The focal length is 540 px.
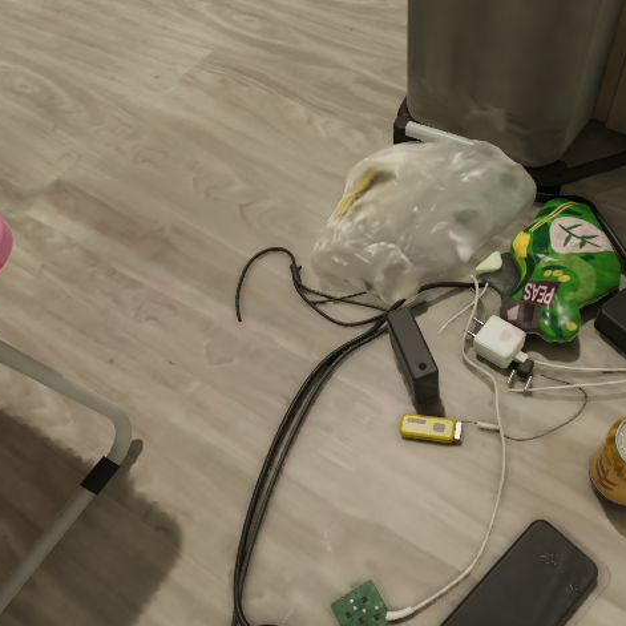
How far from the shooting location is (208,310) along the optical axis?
2.276ft

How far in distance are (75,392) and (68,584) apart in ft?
0.623

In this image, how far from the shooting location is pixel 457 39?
2.095 ft

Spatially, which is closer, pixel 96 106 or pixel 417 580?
pixel 417 580

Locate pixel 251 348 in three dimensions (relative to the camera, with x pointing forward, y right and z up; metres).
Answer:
(0.646, -0.062, -0.053)

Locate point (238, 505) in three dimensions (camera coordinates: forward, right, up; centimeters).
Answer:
(53.8, -6.9, -20.3)

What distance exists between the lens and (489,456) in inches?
19.82

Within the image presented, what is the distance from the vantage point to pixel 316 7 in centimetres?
102.9

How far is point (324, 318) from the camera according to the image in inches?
25.52

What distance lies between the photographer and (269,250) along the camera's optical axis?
72.5 centimetres

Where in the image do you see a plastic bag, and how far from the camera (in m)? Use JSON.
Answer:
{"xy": [404, 239], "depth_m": 0.621}

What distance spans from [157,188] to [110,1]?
51.5cm

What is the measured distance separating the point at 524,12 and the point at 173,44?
25.95 inches

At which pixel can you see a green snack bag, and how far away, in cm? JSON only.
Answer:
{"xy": [552, 253], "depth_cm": 59.0}

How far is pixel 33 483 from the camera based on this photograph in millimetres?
608

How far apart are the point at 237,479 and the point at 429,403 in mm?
216

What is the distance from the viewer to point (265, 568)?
0.495 meters
